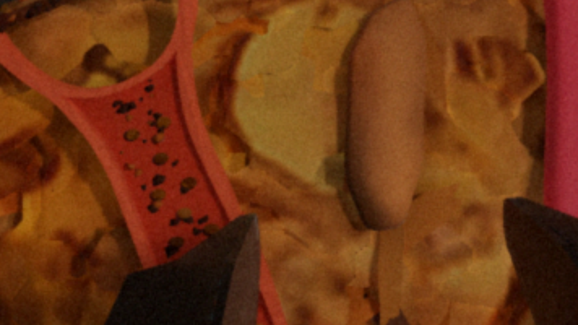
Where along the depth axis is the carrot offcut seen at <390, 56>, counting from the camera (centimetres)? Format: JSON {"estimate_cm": 20.8}
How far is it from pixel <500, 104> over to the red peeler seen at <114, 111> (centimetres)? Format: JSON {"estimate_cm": 9.7}
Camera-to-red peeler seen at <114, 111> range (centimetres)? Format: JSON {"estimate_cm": 20.3}
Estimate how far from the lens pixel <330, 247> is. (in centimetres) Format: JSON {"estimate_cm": 20.9}
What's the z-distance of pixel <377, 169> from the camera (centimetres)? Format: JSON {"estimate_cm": 20.4}
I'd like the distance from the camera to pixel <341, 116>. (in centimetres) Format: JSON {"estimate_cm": 21.0}
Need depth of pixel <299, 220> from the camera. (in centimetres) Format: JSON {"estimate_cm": 20.7}
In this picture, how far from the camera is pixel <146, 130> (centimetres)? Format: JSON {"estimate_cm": 20.4}
